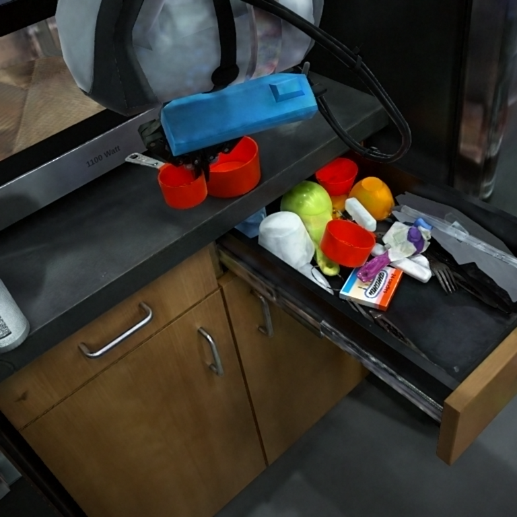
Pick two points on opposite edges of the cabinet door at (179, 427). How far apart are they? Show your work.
Physical span ≈ 34.0 cm
Edges: (75, 502), (243, 381)
Apparent span = √((243 − 75)² + (502 − 381)²) = 207 px
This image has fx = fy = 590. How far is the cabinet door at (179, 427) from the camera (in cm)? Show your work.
Depth = focal length × physical span ÷ apparent span = 590 × 34.0 ÷ 207 = 96.9 cm
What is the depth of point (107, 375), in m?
0.83
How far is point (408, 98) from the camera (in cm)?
88.0
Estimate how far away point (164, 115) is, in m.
0.49
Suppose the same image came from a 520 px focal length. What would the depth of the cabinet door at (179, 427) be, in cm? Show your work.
Depth = focal length × physical span ÷ apparent span = 520 × 34.0 ÷ 207 = 85.4 cm
